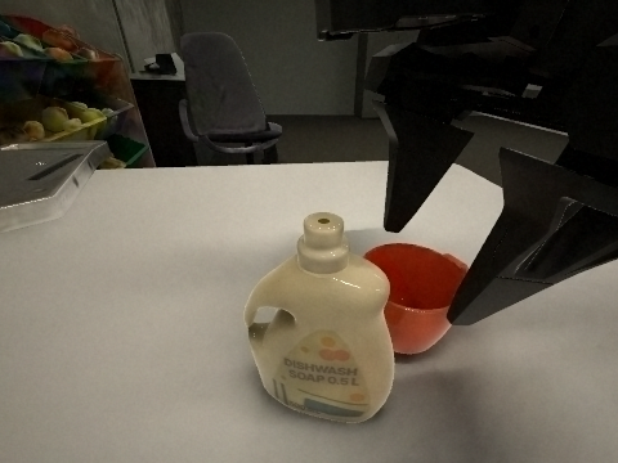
- Report the depth value at the spot at pixel <600, 215>. Use centimetres.
- approximately 7.6 cm
- which one is more distant the soap bottle at <301, 363> or the chair at <237, 98>
- the chair
- What's the camera's distance to the spot at pixel <9, 245>? Use centimetres.
- approximately 25.9 cm
